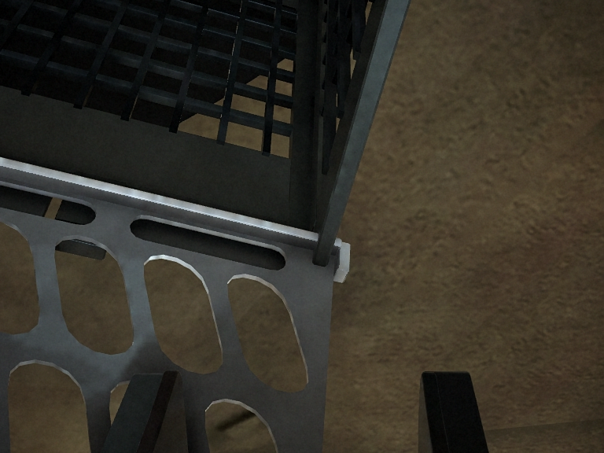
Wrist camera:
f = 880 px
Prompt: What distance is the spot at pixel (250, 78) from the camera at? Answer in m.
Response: Looks like 0.320 m.

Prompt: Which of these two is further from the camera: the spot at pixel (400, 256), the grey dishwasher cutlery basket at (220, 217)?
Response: The spot at pixel (400, 256) sits farther back.

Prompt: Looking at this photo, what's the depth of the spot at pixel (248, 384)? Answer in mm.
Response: 152 mm from the camera.

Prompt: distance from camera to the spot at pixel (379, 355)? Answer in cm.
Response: Looks like 141.5 cm.

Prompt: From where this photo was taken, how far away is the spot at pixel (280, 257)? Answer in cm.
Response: Looks like 17.6 cm.

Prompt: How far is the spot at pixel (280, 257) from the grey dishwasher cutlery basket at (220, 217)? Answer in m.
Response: My estimate is 0.015 m.

